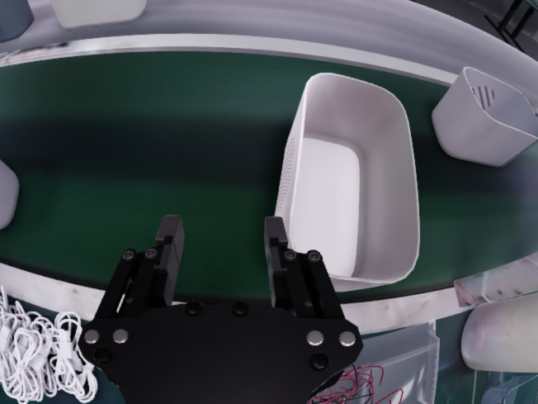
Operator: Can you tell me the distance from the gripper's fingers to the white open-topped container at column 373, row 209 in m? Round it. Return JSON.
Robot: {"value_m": 0.23}
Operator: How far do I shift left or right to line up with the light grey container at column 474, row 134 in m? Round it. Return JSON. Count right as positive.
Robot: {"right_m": 0.36}
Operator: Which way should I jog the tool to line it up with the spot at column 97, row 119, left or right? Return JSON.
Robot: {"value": "left"}
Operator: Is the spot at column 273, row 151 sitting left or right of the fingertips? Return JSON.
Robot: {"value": "right"}
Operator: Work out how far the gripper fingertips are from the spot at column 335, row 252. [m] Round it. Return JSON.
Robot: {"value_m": 0.21}
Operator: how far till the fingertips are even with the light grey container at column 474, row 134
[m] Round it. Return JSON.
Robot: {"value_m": 0.18}
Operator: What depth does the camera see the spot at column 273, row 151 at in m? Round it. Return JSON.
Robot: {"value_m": 0.36}
